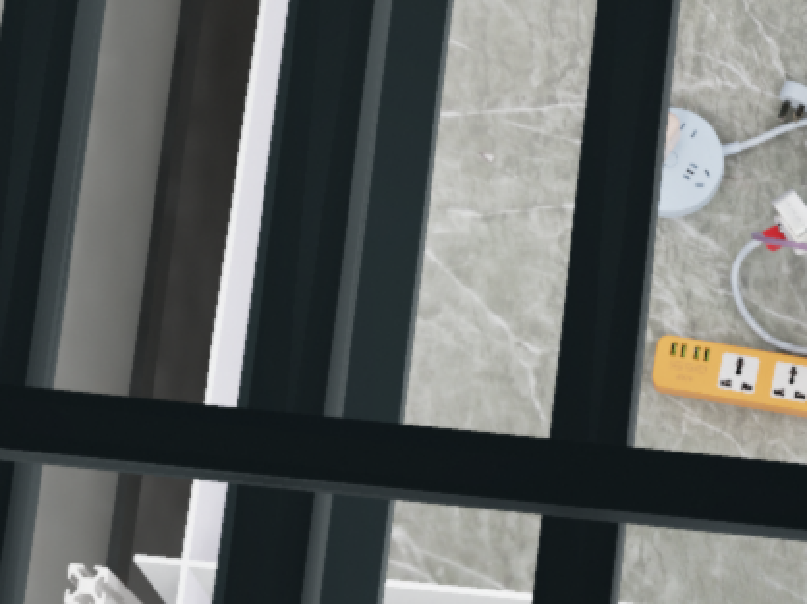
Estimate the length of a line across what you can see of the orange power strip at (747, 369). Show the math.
Physical span ~ 5.4 cm
Edges: (741, 406), (751, 349)
Span in pixels = sqrt((751 - 741)**2 + (406 - 349)**2) = 58 px
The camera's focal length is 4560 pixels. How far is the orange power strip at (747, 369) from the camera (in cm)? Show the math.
Distance from the camera = focal length * physical span / span in pixels = 4560 * 5.4 / 58 = 424.6 cm
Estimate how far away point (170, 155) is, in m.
5.04
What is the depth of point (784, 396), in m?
4.21
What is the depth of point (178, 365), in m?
5.07
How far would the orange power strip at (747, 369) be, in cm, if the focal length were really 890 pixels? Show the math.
Distance from the camera = focal length * physical span / span in pixels = 890 * 5.4 / 58 = 82.9 cm
